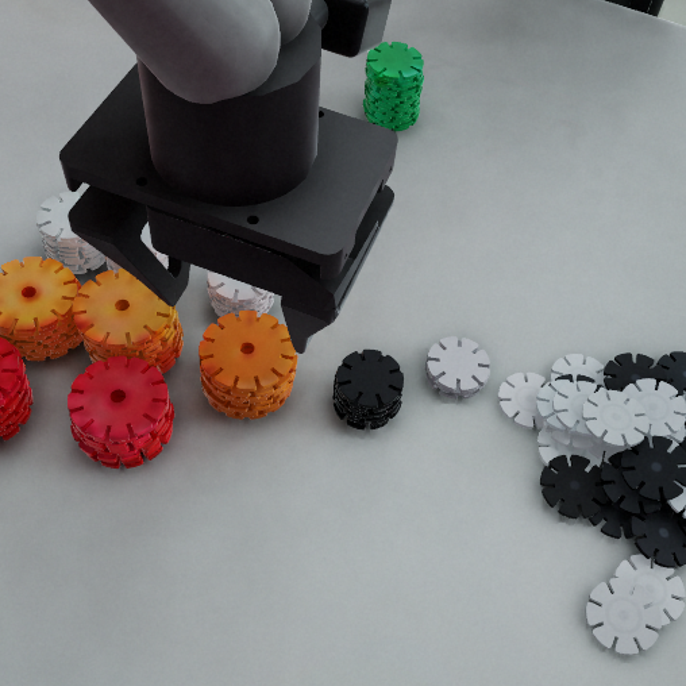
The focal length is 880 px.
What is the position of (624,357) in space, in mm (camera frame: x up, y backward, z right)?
(-7, -445, 144)

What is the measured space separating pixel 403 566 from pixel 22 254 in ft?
0.839

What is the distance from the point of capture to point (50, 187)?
494 millimetres

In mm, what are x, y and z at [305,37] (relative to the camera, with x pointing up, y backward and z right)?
(94, -270, -11)

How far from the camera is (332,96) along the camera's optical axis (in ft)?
1.821

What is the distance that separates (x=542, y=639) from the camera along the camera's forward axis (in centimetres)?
36.8

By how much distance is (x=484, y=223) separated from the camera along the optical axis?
0.502 meters

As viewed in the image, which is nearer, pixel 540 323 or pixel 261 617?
pixel 261 617

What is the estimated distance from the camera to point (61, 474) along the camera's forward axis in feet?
1.298

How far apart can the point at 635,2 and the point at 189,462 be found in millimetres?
550

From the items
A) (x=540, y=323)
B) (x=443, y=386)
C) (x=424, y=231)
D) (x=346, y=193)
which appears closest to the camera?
(x=346, y=193)

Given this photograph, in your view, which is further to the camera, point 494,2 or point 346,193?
point 494,2

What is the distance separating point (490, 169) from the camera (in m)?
0.528

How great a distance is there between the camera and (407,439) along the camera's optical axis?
418 mm

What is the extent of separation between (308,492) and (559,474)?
4.61 inches

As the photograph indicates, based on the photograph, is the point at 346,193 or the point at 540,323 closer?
the point at 346,193

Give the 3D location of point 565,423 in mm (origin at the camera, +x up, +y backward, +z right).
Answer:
(-38, -411, 105)

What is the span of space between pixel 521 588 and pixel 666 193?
0.897 feet

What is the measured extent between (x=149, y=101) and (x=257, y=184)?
1.62 inches

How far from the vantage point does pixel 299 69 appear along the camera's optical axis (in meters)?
0.261

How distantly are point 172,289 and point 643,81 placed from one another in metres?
0.380

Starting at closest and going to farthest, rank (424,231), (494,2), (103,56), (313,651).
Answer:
(313,651) → (424,231) → (103,56) → (494,2)

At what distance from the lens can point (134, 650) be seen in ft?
1.164
